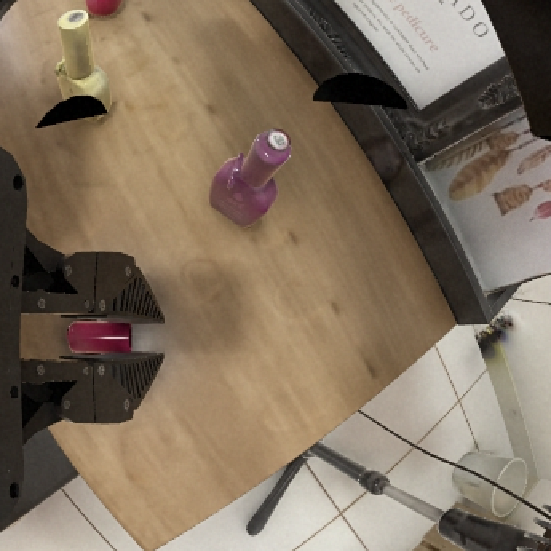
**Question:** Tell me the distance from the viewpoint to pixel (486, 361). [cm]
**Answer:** 128.4 centimetres

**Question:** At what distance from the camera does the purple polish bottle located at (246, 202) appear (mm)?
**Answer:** 199 millimetres

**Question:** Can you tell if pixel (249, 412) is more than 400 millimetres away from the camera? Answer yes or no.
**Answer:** No

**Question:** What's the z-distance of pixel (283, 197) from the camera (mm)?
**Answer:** 250 millimetres

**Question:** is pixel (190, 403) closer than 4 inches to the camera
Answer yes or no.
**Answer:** No

